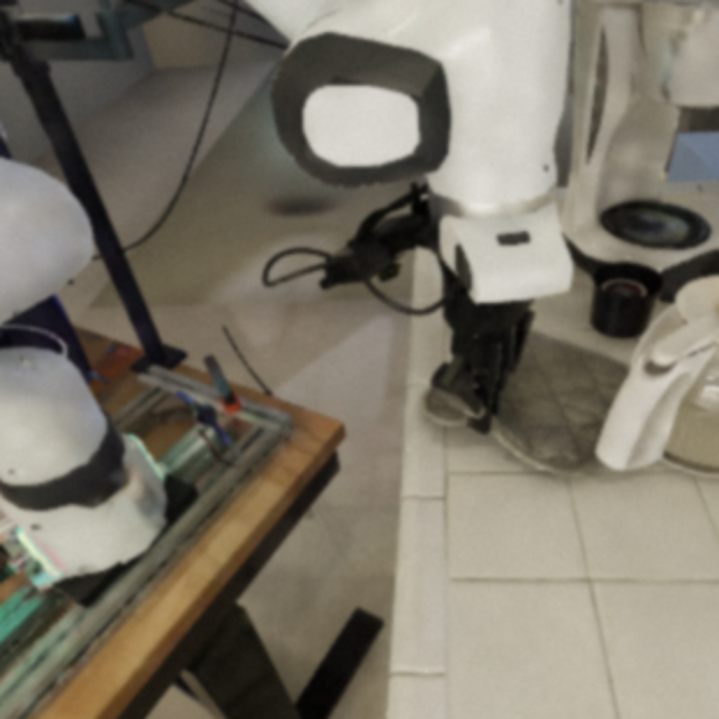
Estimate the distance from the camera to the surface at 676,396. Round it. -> I'd estimate 45 cm.
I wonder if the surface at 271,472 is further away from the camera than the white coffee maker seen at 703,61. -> yes
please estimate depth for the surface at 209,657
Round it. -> I'd estimate 73 cm.
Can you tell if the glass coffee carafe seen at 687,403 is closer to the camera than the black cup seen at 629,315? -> yes
